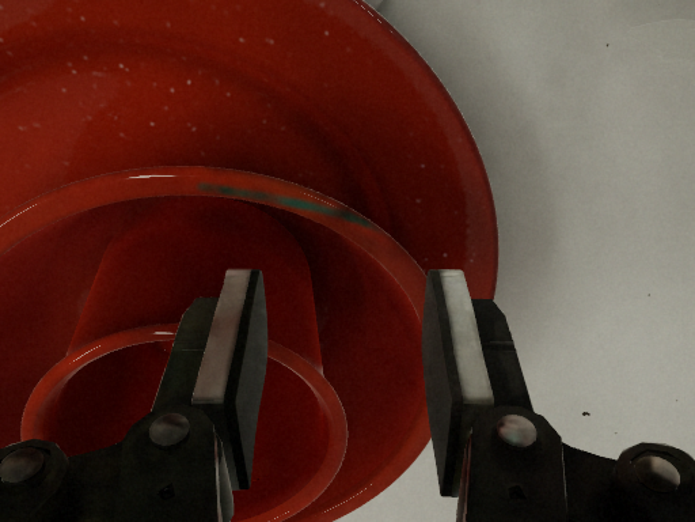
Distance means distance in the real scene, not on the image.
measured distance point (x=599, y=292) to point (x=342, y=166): 13.8 cm.
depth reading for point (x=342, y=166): 24.4 cm.
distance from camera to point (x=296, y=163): 24.4 cm.
